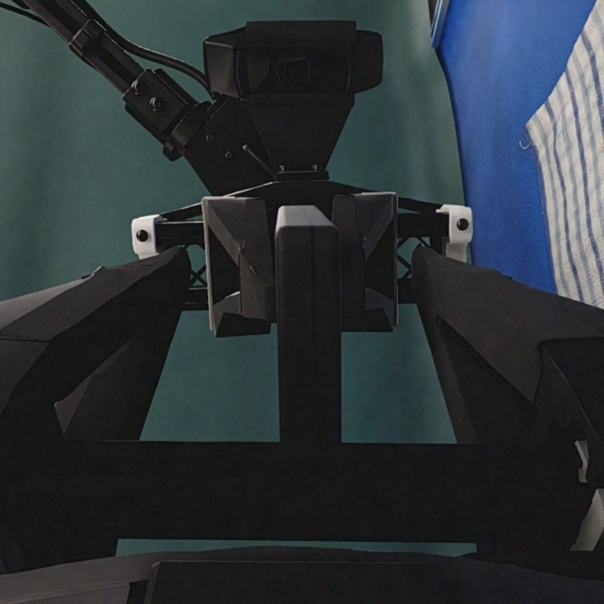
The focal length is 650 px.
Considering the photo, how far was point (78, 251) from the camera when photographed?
0.654 m

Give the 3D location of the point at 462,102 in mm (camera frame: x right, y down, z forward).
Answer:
(156, -194, 628)

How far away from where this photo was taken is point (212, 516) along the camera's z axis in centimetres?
9.0

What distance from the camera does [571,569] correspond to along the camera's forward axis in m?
0.075

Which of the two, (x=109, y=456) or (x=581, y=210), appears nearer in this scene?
(x=109, y=456)

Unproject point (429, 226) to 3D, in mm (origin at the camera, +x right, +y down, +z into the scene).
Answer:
(57, -33, 287)

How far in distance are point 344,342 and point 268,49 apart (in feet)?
1.129

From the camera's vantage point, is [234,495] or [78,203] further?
[78,203]

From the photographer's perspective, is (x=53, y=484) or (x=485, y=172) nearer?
(x=53, y=484)

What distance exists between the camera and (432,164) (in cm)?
65.7

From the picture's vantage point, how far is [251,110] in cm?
33.3

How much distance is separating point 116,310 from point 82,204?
1.957ft

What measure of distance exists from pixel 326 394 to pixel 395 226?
0.501 feet

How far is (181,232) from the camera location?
0.287m

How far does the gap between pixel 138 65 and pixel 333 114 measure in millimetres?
142

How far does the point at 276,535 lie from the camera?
89 millimetres

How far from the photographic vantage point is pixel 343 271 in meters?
0.217
